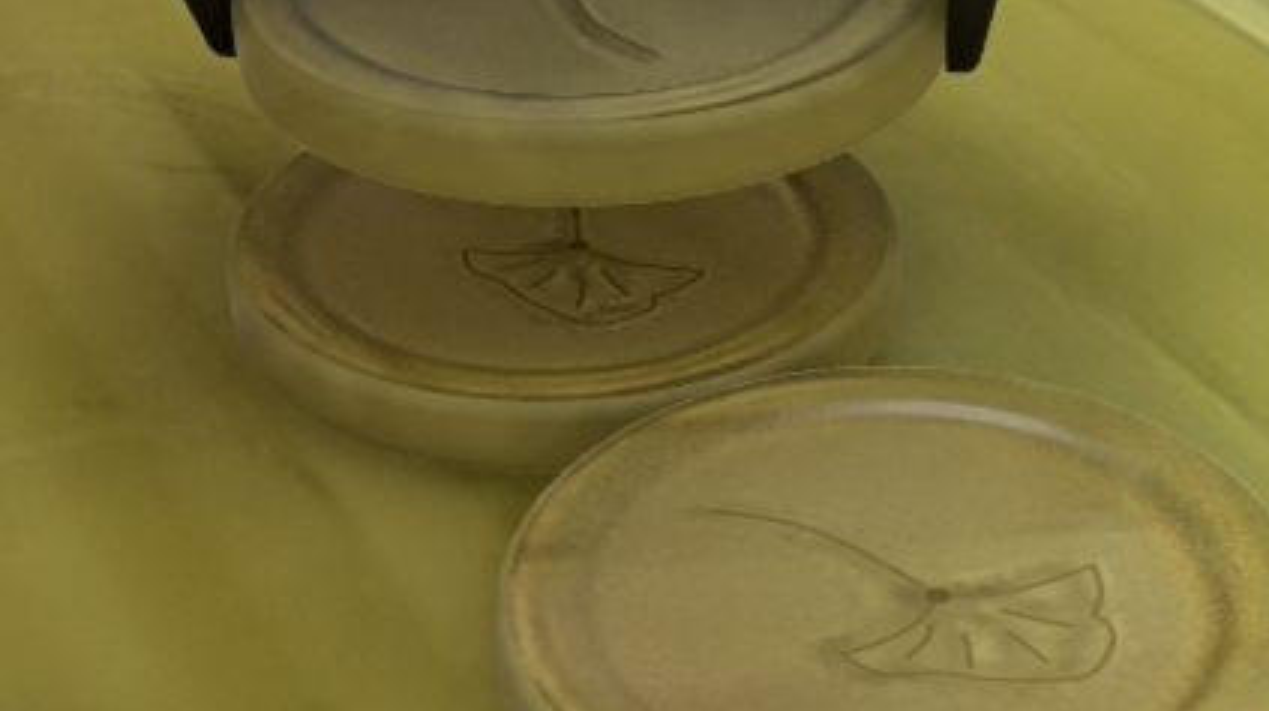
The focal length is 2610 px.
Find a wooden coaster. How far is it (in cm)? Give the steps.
Location: (565, 73)
Opposite edges: (231, 21), (945, 21)
Size in the image = 945 - 231 = 714 px
Real size ≈ 7.5 cm
Depth = focal length · real size / size in the image = 2610 · 7.5 / 714 = 27.4 cm
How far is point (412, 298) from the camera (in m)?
0.297
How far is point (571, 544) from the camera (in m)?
0.257
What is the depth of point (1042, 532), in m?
0.260
